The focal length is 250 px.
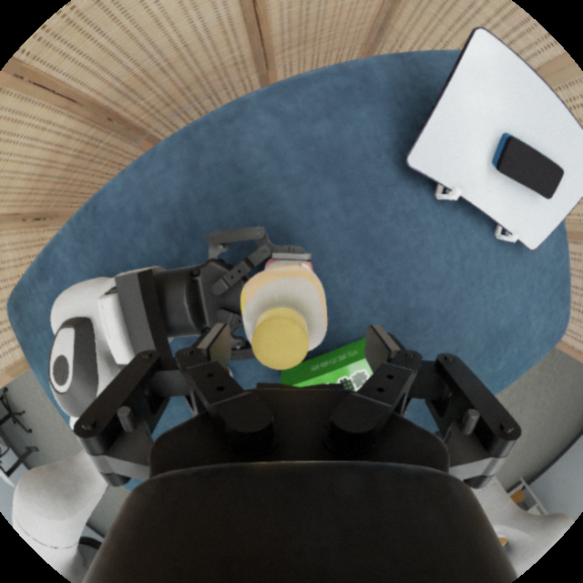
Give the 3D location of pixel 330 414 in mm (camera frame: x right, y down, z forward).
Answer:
(12, 37, 68)

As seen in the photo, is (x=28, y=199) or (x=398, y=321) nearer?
(x=398, y=321)

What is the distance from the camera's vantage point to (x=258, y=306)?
0.517 feet

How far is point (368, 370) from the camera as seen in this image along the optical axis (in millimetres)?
322

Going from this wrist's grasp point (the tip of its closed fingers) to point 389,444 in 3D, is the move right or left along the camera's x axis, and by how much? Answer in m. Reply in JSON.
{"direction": "right", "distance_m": 0.021}

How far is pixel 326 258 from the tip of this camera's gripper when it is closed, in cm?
20.9

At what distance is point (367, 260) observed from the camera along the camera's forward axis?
34.3 centimetres

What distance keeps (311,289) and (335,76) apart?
0.344 meters

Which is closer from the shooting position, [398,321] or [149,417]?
[149,417]

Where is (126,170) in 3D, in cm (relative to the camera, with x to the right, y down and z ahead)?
(-26.5, -19.4, 31.1)

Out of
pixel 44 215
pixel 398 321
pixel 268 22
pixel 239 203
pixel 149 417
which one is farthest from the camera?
pixel 44 215

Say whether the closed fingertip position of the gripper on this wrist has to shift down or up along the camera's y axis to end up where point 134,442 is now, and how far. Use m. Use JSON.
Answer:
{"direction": "down", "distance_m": 0.018}

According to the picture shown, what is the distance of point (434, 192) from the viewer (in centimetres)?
31.7

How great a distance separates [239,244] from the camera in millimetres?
339

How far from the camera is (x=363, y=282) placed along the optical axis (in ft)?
1.148

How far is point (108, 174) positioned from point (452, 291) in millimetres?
1154

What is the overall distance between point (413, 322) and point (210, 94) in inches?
35.75

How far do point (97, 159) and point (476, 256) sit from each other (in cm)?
109.9

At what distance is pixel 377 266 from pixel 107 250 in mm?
434

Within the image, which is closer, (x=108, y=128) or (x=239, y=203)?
(x=239, y=203)

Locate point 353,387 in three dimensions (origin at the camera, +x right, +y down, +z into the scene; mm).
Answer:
(87, 134, 327)

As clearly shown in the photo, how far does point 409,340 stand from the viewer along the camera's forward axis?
37.0 cm

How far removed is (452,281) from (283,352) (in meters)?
0.345

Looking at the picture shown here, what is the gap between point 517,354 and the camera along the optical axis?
38.1 cm

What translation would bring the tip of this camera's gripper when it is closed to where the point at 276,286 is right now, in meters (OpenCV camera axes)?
(-0.014, -0.031, 0.007)

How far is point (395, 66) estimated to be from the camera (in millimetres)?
266

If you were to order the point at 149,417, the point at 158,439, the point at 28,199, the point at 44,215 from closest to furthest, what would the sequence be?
1. the point at 158,439
2. the point at 149,417
3. the point at 28,199
4. the point at 44,215
